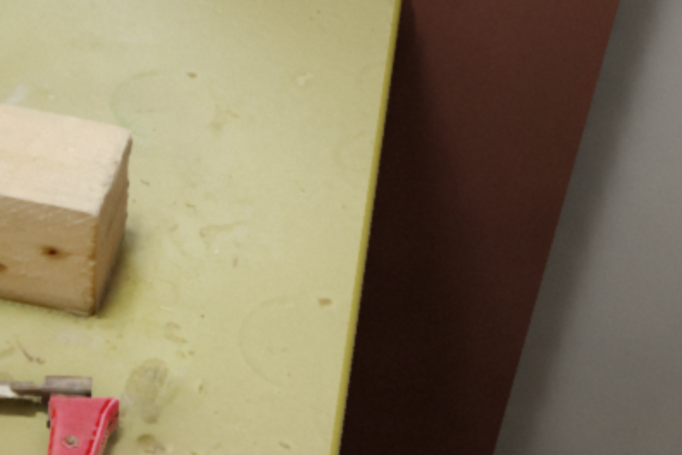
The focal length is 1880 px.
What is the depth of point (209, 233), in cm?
113.4
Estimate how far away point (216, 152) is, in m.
1.196
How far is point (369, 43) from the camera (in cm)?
131.9
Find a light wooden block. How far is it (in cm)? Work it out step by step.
Position in the image: (68, 186)
Endpoints: (21, 303), (58, 114)
Span in the image = sqrt((58 - 21)^2 + (303 - 114)^2) = 193 px
Actual span: about 10.9 cm
Depth = focal length * actual span / span in the image = 1880 * 10.9 / 193 = 106.2 cm
